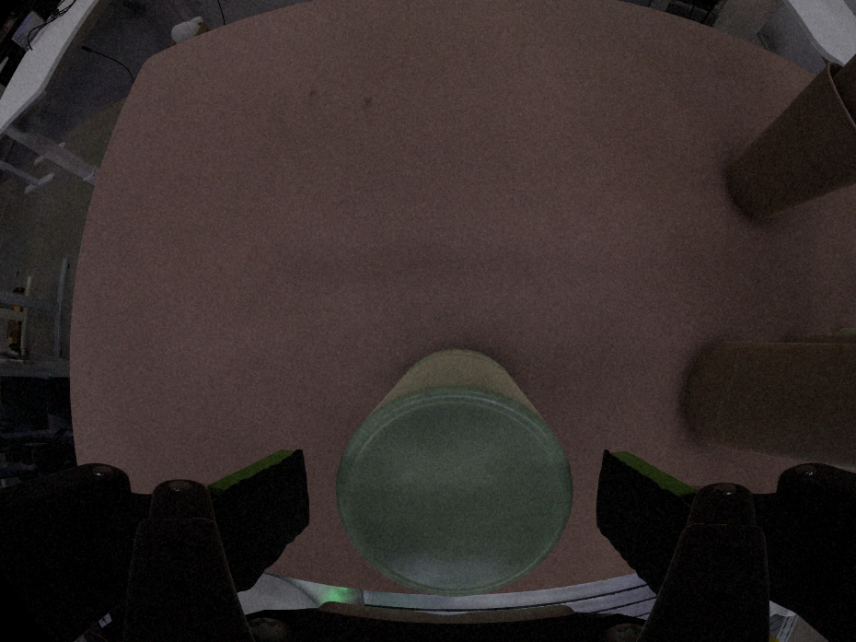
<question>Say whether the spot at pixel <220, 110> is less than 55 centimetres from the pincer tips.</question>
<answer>yes</answer>
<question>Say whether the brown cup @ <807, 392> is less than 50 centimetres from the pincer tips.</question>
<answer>yes</answer>
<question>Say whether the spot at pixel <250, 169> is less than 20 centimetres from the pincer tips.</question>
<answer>no</answer>
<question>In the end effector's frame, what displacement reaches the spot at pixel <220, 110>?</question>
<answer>left: 24.5 centimetres, up: 27.7 centimetres, forward: 14.8 centimetres</answer>
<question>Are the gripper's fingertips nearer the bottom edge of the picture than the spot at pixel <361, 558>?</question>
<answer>no</answer>
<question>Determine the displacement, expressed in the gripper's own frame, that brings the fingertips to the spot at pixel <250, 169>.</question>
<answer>left: 18.3 centimetres, up: 19.4 centimetres, forward: 14.8 centimetres</answer>
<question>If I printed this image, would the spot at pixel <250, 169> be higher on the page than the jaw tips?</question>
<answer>yes</answer>
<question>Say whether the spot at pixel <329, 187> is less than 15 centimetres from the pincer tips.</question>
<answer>no</answer>
